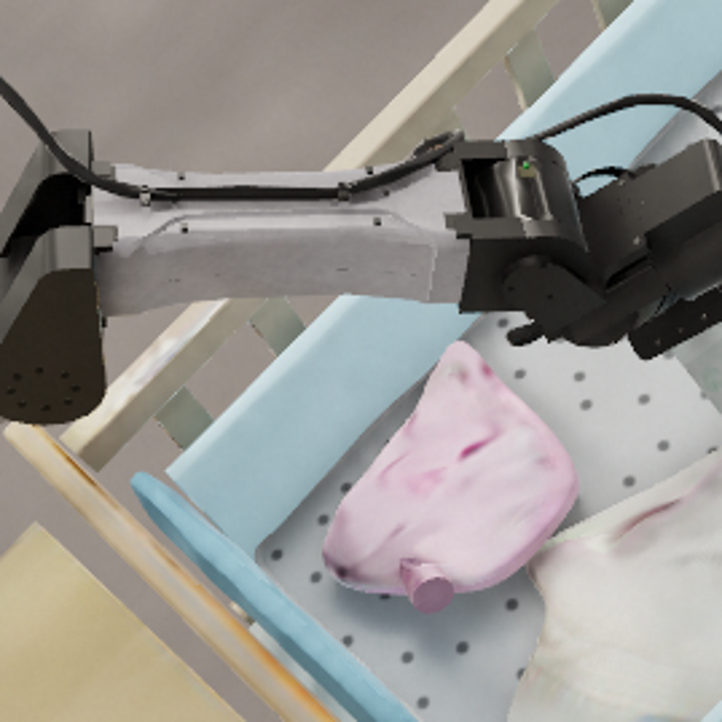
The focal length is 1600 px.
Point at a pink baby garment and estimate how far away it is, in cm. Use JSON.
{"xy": [503, 465], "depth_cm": 110.1}
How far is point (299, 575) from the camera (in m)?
1.17
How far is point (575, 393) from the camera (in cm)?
117.2
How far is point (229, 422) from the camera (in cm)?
111.6
